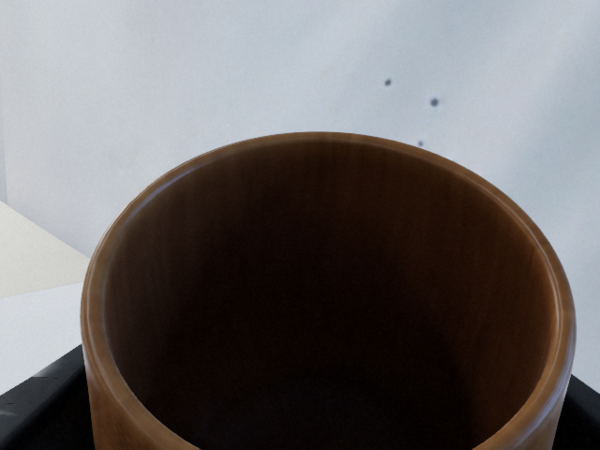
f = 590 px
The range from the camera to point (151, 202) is nine centimetres.
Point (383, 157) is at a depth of ten centimetres.
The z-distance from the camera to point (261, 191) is eleven centimetres.
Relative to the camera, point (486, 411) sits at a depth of twelve centimetres.
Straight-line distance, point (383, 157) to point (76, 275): one hundred five centimetres.
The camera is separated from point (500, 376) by eleven centimetres.
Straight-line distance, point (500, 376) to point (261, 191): six centimetres.
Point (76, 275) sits one hundred seven centimetres from the camera.
